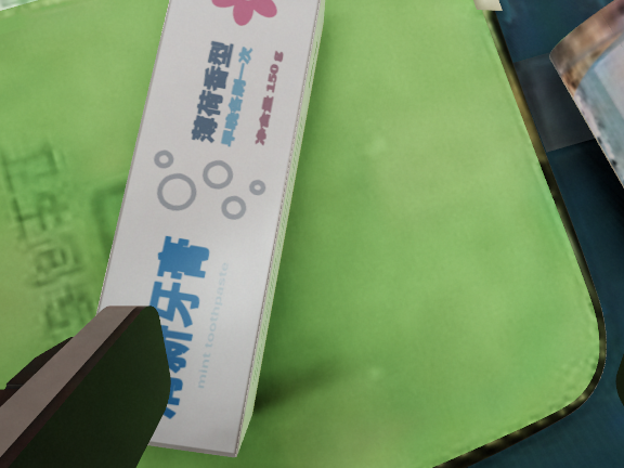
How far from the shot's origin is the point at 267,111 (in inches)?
5.50

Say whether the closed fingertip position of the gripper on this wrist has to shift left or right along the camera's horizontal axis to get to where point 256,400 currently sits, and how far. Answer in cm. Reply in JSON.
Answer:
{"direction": "left", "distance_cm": 4.1}

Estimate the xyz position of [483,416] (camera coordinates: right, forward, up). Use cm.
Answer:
(8.0, 16.9, -8.5)

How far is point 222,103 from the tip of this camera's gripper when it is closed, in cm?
10.7

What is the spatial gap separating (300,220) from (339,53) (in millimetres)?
87

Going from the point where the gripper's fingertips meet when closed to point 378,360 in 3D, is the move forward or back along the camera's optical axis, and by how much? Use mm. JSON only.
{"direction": "forward", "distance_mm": 98}

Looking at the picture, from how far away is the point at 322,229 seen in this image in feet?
0.579

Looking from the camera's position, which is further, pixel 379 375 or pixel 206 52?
pixel 379 375

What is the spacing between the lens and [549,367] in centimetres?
17.2

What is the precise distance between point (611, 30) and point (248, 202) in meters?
0.163

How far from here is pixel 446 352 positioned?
172 millimetres

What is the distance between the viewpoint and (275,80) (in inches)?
5.55

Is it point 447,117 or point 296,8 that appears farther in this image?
point 447,117

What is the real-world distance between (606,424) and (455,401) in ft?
0.250

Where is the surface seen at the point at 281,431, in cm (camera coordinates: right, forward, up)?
(-1.4, 16.7, -8.9)

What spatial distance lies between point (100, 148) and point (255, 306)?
0.371 feet

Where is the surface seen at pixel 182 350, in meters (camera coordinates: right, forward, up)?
(-0.045, 0.130, -0.040)

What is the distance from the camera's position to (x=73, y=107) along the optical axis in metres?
0.180

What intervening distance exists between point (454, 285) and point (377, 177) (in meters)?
0.064

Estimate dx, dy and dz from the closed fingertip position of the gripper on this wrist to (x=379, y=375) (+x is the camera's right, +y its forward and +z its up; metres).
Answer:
(0.016, 0.097, -0.047)

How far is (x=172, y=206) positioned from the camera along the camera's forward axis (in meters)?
0.135

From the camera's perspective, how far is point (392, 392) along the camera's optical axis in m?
0.169

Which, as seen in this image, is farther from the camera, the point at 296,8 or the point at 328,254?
the point at 328,254

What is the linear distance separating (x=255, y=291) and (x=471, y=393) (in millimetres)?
116

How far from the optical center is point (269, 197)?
5.38 inches
